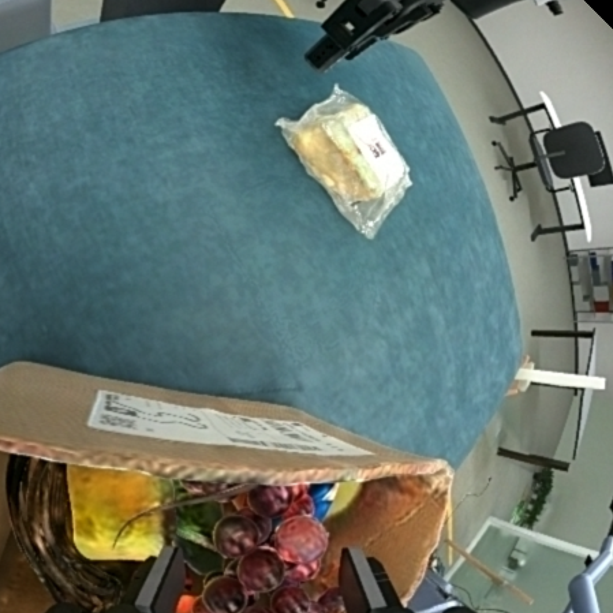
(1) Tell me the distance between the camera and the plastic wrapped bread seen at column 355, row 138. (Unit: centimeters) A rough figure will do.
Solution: 26 centimeters
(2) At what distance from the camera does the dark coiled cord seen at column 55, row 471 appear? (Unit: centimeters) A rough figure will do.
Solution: 15 centimeters
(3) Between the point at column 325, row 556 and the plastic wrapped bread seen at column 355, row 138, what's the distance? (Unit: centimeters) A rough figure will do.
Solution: 34 centimeters
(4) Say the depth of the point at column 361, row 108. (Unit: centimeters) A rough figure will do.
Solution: 27 centimeters
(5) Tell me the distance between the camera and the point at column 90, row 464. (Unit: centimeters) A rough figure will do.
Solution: 6 centimeters
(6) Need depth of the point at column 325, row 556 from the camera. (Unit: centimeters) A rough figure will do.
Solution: 18 centimeters
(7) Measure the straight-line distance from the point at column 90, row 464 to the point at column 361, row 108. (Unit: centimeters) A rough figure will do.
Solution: 33 centimeters
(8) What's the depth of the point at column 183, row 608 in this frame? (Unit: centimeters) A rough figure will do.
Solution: 12 centimeters
